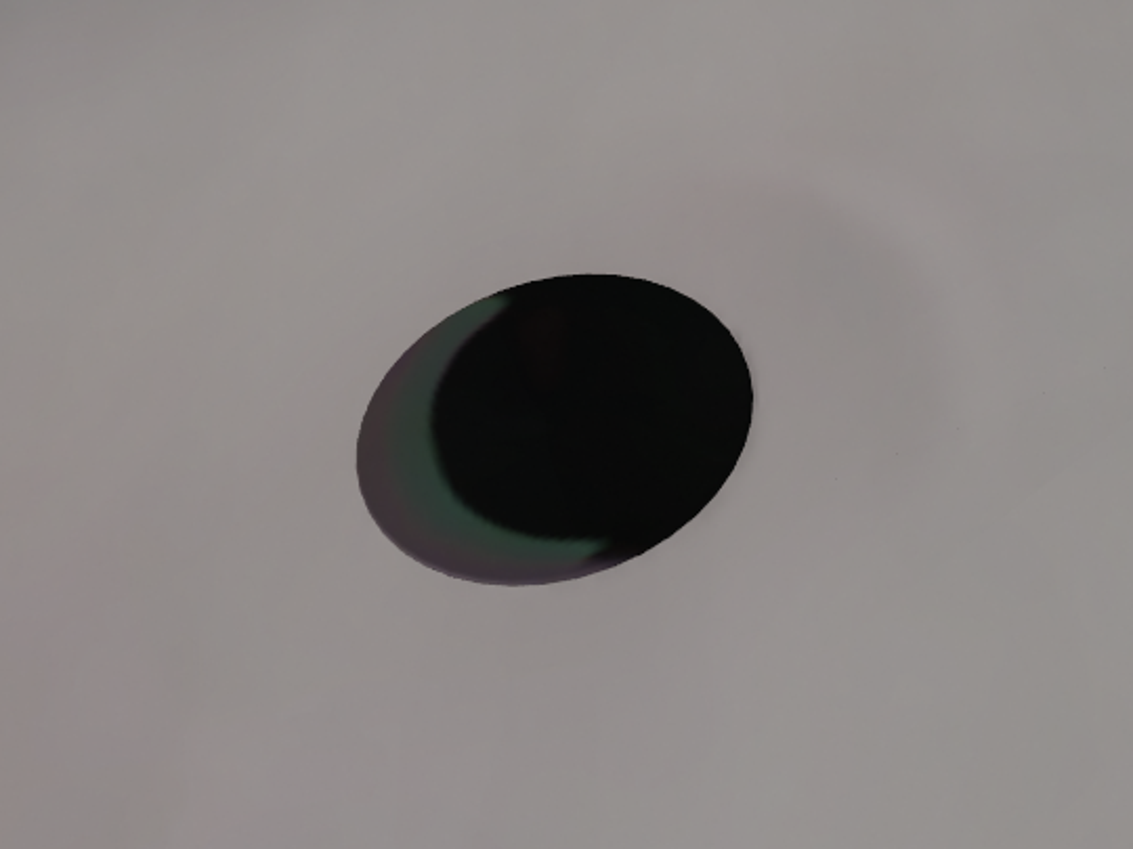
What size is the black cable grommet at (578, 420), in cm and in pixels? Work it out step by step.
Actual size ≈ 4.8 cm
Opposite edges: (360, 494), (746, 365)
Apparent size = sqrt((746 - 360)^2 + (494 - 365)^2) = 407 px
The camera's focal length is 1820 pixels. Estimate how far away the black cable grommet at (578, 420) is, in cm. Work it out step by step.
Depth = focal length * actual size / apparent size = 1820 * 4.8 / 407 = 21.5 cm
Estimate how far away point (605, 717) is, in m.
0.191
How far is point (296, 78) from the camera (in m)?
0.268
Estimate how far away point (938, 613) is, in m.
0.193
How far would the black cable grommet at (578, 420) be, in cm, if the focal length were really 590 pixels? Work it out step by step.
Depth = focal length * actual size / apparent size = 590 * 4.8 / 407 = 7.0 cm
